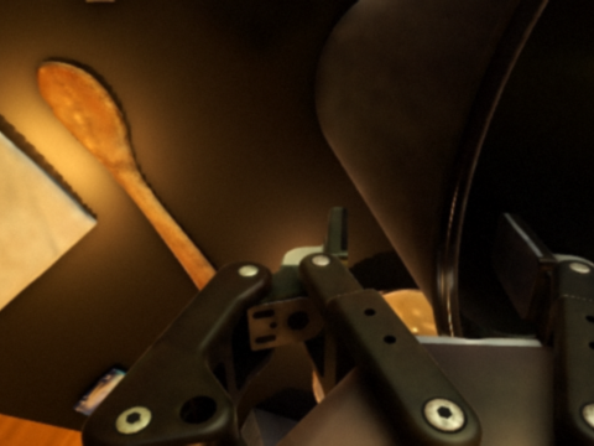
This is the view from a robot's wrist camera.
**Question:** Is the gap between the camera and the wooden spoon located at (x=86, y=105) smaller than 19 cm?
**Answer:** No.

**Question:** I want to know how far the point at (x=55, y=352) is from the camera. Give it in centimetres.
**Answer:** 41.0 cm.

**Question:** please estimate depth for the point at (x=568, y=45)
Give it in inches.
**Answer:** 13.0 in.

